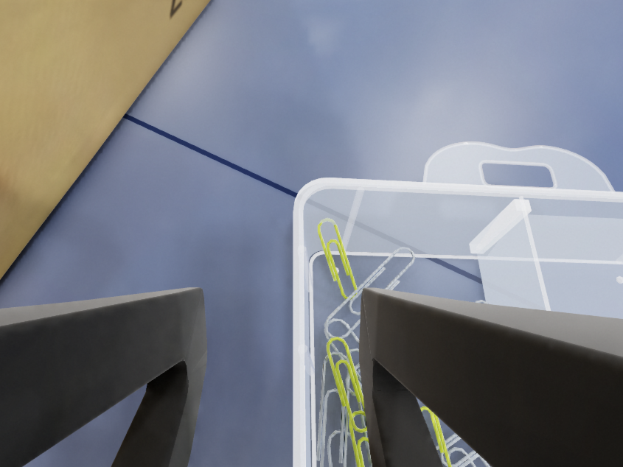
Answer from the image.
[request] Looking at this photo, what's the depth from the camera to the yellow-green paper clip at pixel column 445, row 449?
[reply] ~15.0 centimeters
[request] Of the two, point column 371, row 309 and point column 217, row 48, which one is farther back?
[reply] point column 217, row 48
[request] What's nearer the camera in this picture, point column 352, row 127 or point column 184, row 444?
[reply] point column 184, row 444
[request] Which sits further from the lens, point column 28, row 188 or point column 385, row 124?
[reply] point column 385, row 124
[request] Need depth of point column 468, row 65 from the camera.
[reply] ~23.5 centimeters
